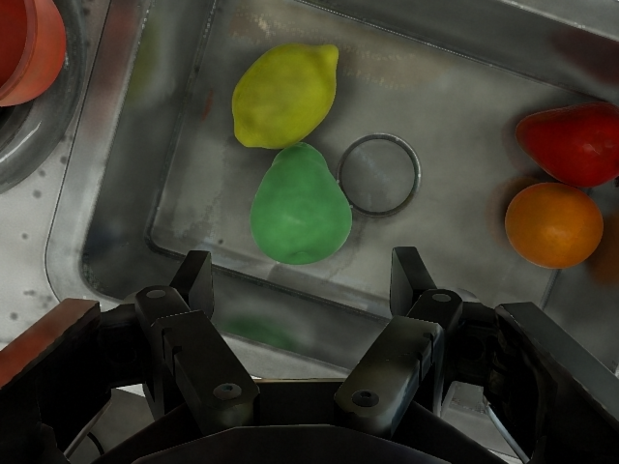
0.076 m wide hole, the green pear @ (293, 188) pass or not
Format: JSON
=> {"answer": true}
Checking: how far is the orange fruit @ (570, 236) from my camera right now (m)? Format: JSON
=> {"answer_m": 0.284}
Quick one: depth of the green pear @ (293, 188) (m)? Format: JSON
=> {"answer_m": 0.276}
